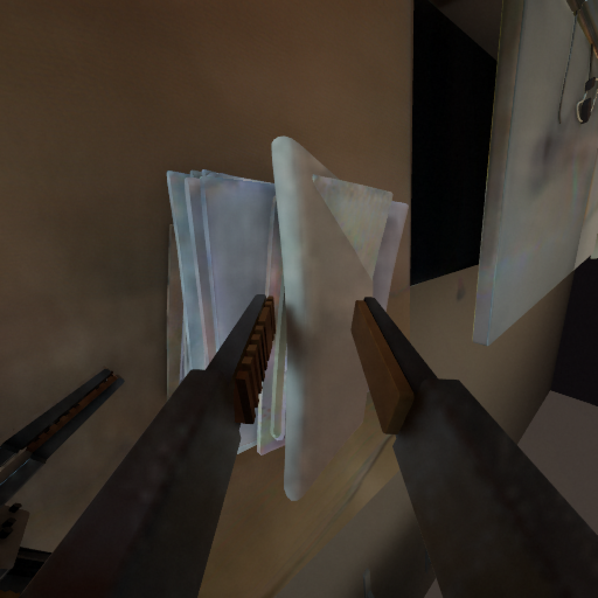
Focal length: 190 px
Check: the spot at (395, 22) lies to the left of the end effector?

no

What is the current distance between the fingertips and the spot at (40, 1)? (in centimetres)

22.8

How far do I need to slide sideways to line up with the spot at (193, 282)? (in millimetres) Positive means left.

68

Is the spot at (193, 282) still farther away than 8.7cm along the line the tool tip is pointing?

no

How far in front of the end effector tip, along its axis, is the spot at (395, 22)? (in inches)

11.6

